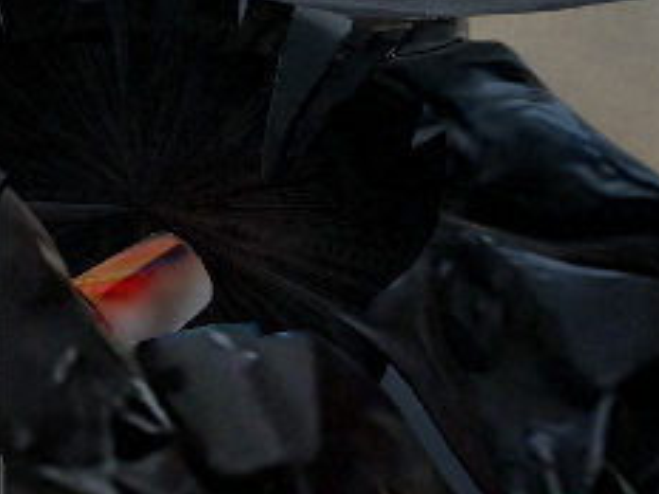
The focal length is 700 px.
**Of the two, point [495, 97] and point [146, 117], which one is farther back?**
point [146, 117]

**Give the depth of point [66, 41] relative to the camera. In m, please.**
0.475

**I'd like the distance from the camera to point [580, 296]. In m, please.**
0.258

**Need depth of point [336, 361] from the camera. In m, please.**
0.199

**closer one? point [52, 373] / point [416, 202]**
point [52, 373]

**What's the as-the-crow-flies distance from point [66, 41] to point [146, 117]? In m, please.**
0.106

